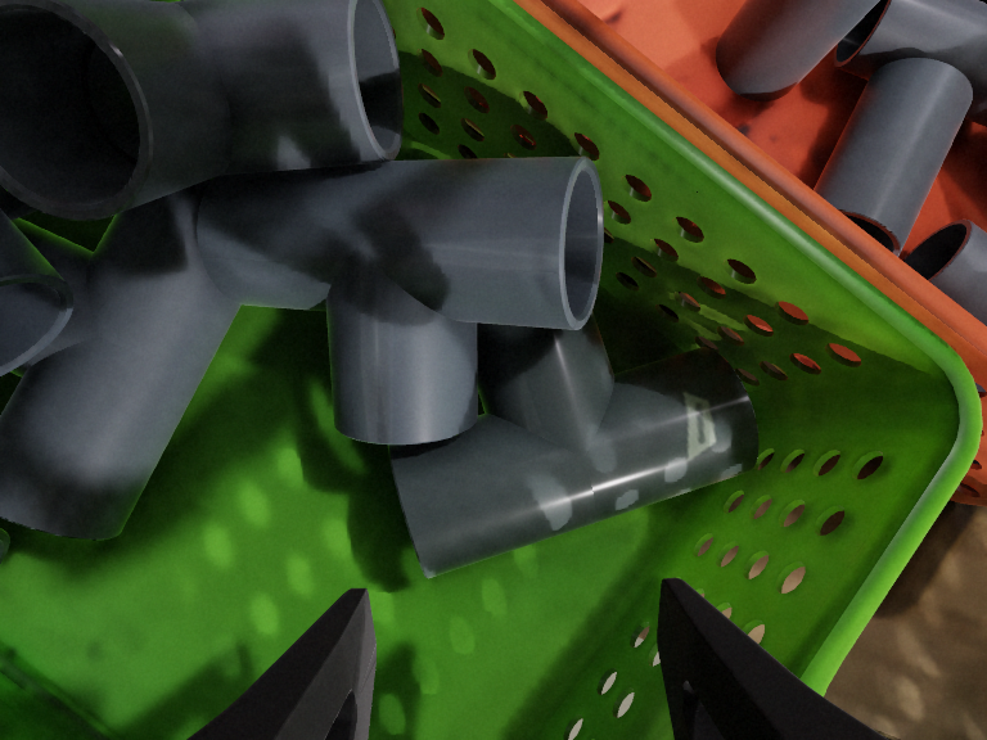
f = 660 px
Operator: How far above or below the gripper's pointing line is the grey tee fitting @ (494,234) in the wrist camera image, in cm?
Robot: up by 4.9 centimetres
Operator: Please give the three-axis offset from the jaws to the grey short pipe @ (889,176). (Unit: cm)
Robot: right by 11.2 centimetres, up by 5.1 centimetres, forward by 11.7 centimetres
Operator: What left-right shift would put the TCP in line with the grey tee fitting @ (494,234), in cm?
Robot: left by 0.3 centimetres
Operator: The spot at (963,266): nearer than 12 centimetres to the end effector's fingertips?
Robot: no
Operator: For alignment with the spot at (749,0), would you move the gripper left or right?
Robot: right
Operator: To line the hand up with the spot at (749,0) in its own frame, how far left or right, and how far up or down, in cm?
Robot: right by 7.4 centimetres, up by 9.9 centimetres
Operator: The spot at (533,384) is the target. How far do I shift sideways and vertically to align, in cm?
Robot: right by 0.7 centimetres, up by 0.6 centimetres
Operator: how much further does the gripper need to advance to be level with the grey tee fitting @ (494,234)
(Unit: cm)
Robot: around 5.3 centimetres
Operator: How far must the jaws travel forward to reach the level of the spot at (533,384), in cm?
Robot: around 7.1 centimetres
